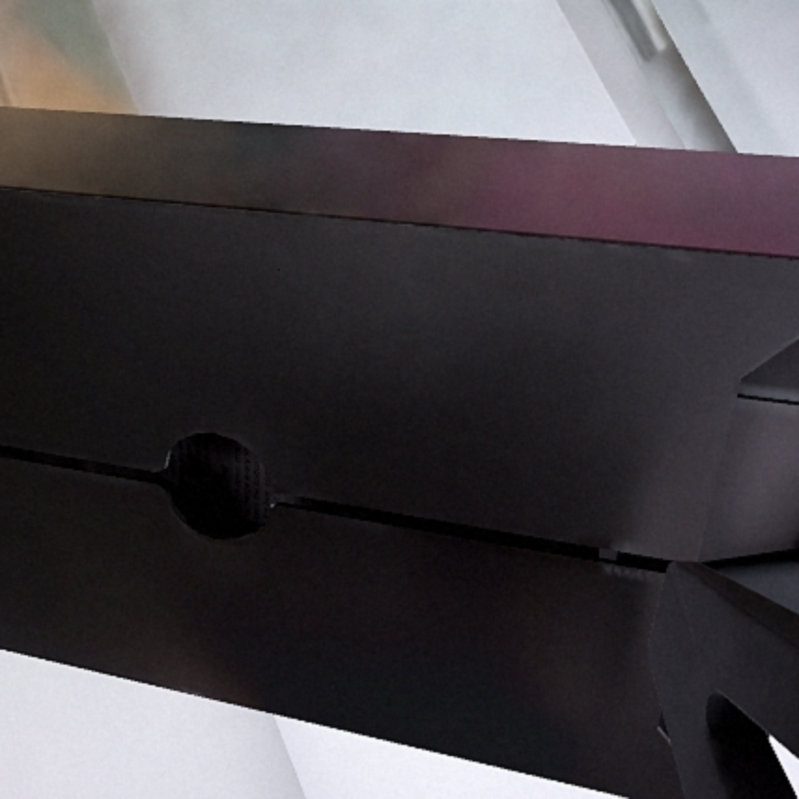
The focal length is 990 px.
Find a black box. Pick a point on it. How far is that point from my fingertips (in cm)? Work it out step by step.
Where the fingertips would meet: at (269, 604), depth ~ 11.4 cm
Black box: at (333, 310), depth ~ 14.6 cm
Forward = object depth - fingertip depth = 14.6 - 11.4 = 3.2 cm
Right of the fingertips ~ 1.0 cm
Down from the fingertips ~ -3.7 cm
Distance = sqrt(forward**2 + right**2 + down**2) = sqrt(3.2**2 + 1.0**2 + (-3.7)**2) = 5.0 cm
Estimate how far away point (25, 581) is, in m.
0.19
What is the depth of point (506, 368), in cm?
14.1
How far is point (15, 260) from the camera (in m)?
0.16
